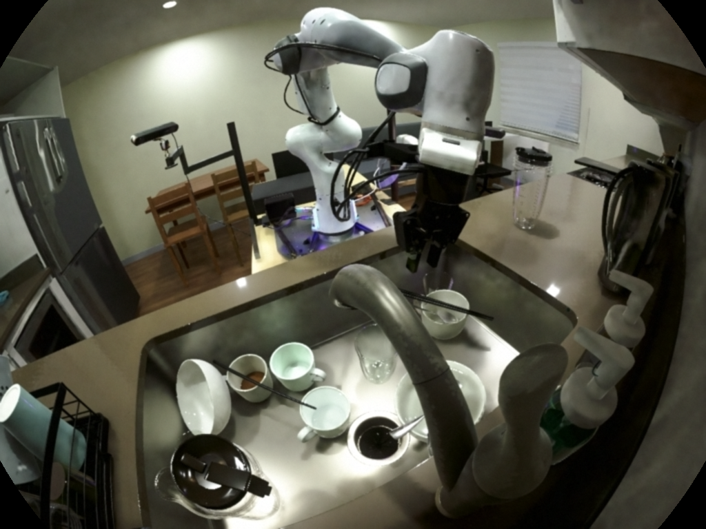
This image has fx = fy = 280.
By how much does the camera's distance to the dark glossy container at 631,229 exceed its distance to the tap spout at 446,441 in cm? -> 17 cm
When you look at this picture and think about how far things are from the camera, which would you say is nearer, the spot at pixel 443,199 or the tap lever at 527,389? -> the tap lever at 527,389
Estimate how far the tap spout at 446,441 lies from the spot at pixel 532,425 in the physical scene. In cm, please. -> 10 cm
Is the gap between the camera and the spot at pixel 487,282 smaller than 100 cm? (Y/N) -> Y
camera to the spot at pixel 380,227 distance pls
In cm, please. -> 108 cm
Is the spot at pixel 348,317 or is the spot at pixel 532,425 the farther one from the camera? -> the spot at pixel 348,317
